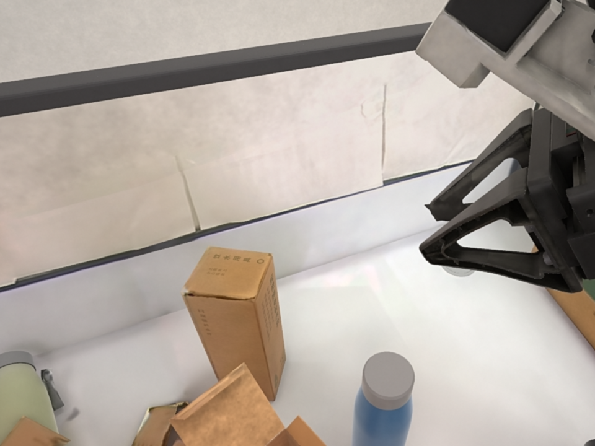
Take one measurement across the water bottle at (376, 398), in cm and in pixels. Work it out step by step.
Real span ≈ 5.1 cm
Endpoints: (355, 397), (412, 401)
Span in the image = sqrt((412 - 355)^2 + (401 - 397)^2) = 57 px
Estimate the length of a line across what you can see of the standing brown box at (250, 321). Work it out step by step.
Real span ≈ 9.8 cm
Endpoints: (195, 329), (280, 318)
Span in the image = sqrt((280 - 195)^2 + (329 - 318)^2) = 86 px
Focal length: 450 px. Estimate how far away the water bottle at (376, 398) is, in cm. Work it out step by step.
Depth = focal length * real span / span in the image = 450 * 5.1 / 57 = 40.3 cm
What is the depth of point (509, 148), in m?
0.234
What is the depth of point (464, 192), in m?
0.259
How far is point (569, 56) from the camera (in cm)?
17.8
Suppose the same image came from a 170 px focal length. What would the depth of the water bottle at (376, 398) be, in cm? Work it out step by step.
Depth = focal length * real span / span in the image = 170 * 5.1 / 57 = 15.2 cm
